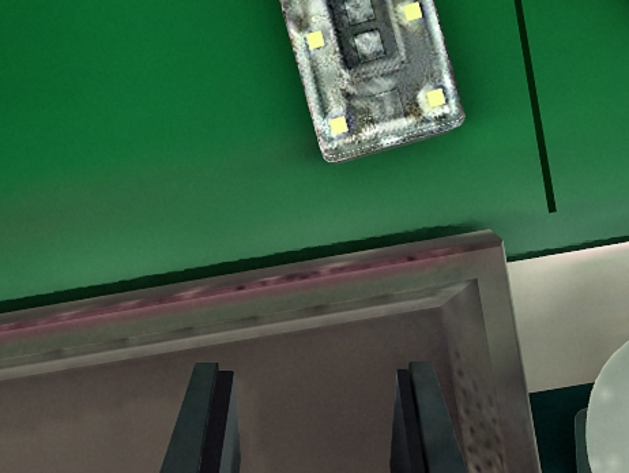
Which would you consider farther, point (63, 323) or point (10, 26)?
point (10, 26)

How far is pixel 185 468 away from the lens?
0.357 ft

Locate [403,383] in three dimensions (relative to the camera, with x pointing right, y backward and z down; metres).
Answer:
(0.015, -0.126, 0.025)

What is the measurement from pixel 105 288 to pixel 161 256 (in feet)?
0.070

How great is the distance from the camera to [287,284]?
20.1cm

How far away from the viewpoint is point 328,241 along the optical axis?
0.776ft

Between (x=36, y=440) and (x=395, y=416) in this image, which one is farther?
(x=36, y=440)

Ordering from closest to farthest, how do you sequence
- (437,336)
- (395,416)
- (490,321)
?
(395,416), (490,321), (437,336)

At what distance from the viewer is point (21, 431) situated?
227mm

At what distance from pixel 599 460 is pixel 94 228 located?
16.6 cm

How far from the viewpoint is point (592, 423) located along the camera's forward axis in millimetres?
169

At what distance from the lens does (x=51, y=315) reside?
210mm

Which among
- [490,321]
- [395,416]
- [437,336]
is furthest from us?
[437,336]

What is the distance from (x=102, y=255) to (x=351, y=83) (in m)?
0.100

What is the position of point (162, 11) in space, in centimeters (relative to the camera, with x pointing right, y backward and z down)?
(-4.9, -23.6, -7.3)

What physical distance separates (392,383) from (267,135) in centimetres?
8.8

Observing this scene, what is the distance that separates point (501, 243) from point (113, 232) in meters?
0.124

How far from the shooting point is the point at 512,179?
233 millimetres

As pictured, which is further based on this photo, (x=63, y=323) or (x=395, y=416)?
(x=63, y=323)

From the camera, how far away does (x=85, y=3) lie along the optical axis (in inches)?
9.35

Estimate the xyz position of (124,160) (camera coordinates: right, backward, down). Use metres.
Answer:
(-0.062, -0.239, -0.025)

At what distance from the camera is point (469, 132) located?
233 mm
